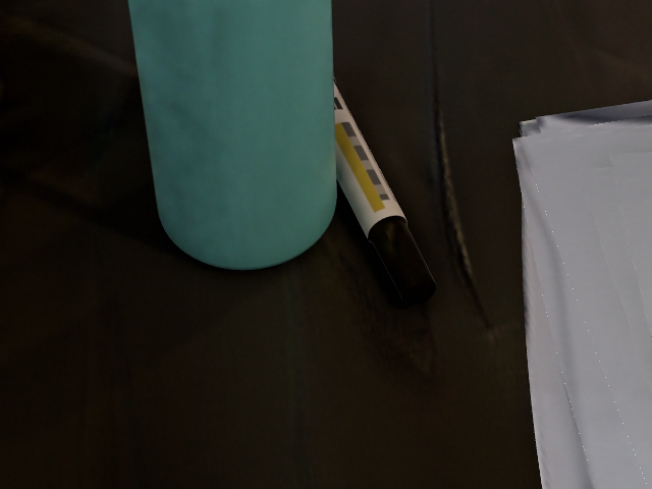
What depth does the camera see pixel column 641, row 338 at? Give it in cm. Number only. 69.2
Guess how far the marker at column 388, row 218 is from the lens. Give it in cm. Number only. 72.0
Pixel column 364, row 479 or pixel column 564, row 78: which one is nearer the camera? pixel column 364, row 479
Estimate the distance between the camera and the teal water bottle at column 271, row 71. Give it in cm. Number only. 64.4
